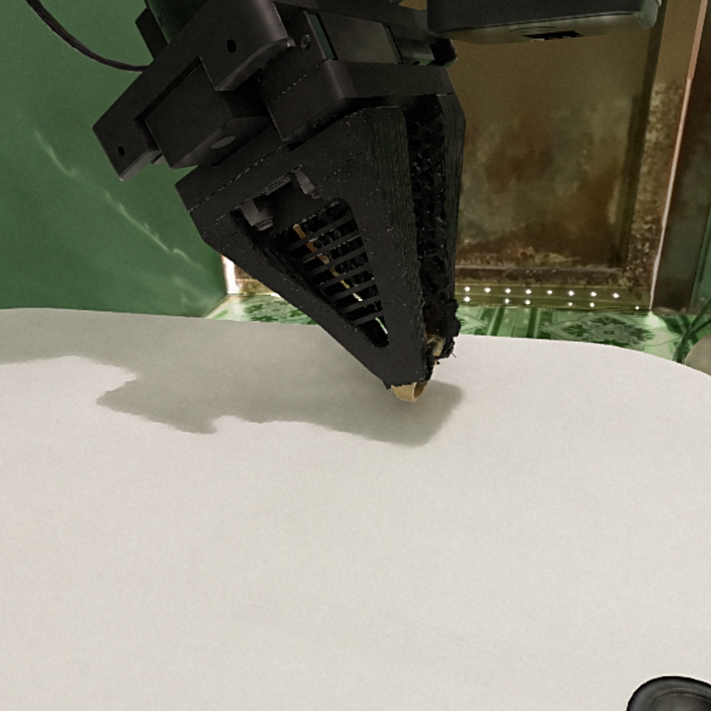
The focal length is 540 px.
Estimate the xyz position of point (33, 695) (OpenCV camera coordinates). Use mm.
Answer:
(-58, 61, 97)

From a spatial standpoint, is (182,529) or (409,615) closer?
(409,615)

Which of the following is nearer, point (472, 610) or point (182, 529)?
point (472, 610)

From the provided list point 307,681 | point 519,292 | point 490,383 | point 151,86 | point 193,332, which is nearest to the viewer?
point 307,681

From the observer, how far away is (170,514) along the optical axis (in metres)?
0.139

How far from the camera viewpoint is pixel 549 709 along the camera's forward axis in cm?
8.6

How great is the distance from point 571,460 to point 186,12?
0.507 ft

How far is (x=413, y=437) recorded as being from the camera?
0.537ft

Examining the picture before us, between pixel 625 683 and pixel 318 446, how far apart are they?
9.9 cm

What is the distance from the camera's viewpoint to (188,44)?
116mm

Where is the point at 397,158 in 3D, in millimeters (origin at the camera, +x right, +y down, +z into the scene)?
(11, -49, 136)

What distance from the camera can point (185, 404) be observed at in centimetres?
19.4

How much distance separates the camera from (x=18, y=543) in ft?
0.439

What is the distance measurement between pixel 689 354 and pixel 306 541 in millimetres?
713

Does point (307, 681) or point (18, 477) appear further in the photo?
point (18, 477)

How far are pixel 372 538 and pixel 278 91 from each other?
0.347 feet

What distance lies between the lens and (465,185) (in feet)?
3.111

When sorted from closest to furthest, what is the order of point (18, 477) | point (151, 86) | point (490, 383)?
point (151, 86), point (18, 477), point (490, 383)

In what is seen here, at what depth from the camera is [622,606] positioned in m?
0.103

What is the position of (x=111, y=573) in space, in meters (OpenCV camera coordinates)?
(-0.055, 0.050, 0.122)

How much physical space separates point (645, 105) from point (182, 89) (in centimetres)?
90.8

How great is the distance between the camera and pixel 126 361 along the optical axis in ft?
0.765
